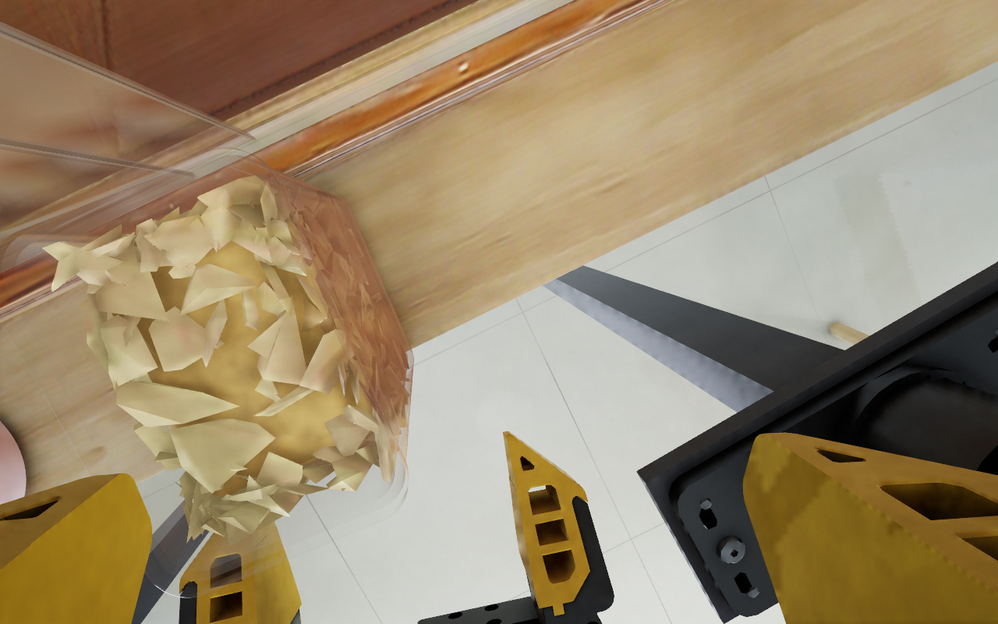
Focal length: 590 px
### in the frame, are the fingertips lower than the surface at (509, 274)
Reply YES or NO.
YES.

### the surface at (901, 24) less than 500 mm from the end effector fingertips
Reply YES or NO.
YES

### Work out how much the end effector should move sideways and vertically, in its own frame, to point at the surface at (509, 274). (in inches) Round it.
Shift 1 in right and 2 in down.

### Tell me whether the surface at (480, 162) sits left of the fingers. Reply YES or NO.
NO

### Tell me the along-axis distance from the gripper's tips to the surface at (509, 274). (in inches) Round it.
6 in more.

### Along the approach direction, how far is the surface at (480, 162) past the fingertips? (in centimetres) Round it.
Approximately 17 cm.

